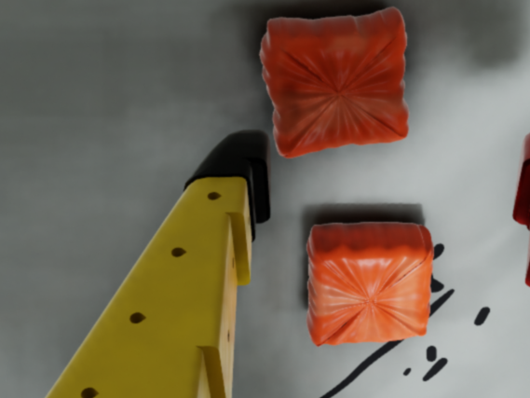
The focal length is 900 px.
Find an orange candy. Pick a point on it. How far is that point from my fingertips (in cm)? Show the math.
Where the fingertips would meet: at (362, 144), depth ~ 12.8 cm
Orange candy: at (358, 87), depth ~ 12.9 cm
Ahead = object depth - fingertip depth = 12.9 - 12.8 = 0.1 cm
Right of the fingertips ~ -0.1 cm
Down from the fingertips ~ -0.8 cm
Total distance = sqrt(ahead**2 + right**2 + down**2) = sqrt(0.1**2 + (-0.1)**2 + (-0.8)**2) = 0.8 cm
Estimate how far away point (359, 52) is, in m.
0.127
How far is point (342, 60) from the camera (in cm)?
12.7
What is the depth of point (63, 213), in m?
0.147
